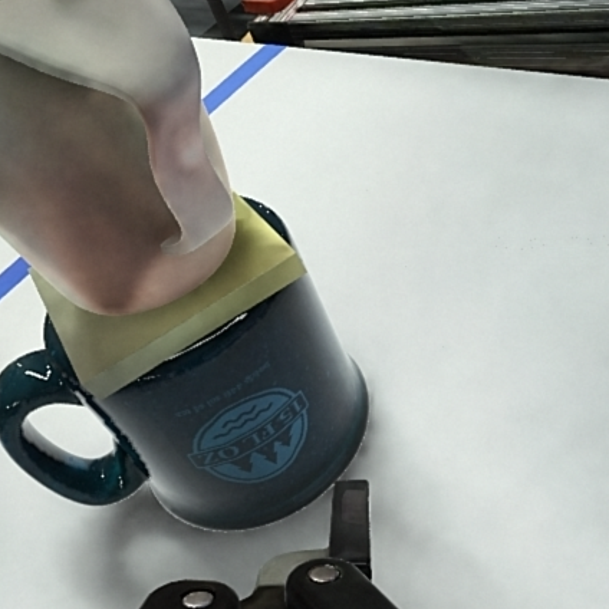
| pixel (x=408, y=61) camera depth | 20.5 in. |
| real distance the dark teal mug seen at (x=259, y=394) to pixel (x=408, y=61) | 13.0 in. |
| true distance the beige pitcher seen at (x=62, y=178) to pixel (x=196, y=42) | 18.9 in. |
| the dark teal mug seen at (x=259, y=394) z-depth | 10.3 in. |
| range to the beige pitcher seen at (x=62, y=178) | 8.3 in. |
